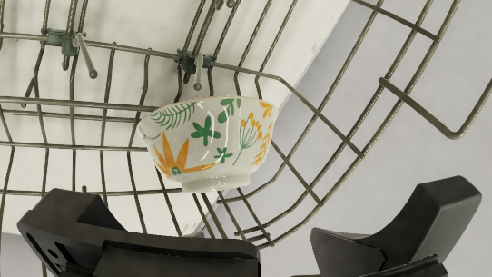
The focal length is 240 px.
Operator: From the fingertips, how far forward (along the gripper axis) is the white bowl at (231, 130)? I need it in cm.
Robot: Approximately 3.5 cm
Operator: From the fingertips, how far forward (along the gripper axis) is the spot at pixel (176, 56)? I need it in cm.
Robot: Approximately 8.2 cm
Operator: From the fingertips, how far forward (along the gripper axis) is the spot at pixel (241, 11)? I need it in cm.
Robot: Approximately 14.2 cm
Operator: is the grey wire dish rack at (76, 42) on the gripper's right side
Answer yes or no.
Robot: No
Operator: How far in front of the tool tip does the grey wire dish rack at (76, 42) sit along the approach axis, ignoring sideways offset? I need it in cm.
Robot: Approximately 1.6 cm
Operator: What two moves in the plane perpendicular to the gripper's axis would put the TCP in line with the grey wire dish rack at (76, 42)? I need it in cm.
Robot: 10.8 cm left, then 12.9 cm up
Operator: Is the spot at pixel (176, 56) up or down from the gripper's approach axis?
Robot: Up
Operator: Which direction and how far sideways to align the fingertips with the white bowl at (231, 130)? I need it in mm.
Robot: 17 mm left
